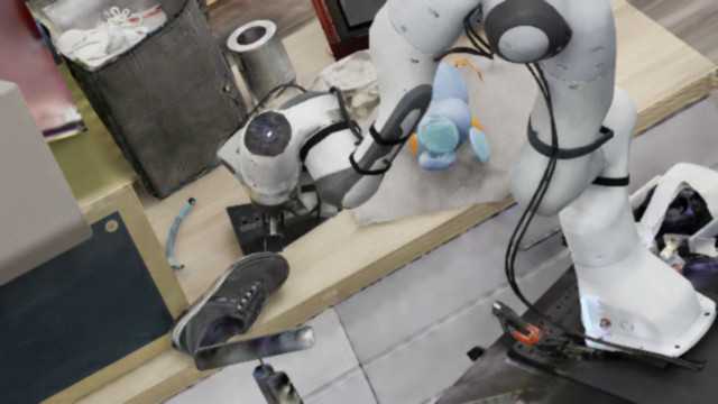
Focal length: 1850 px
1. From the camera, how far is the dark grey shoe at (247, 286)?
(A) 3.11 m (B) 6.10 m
(A)
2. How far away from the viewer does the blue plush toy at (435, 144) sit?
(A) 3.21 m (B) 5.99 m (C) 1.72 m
(A)
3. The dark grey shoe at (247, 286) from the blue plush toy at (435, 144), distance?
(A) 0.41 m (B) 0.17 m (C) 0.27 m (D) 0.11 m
(A)
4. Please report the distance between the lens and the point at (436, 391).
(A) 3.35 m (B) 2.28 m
(A)
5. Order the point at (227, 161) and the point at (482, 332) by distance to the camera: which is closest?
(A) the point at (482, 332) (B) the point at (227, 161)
(B)
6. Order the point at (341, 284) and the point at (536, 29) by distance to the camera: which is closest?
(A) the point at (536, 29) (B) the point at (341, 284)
(A)
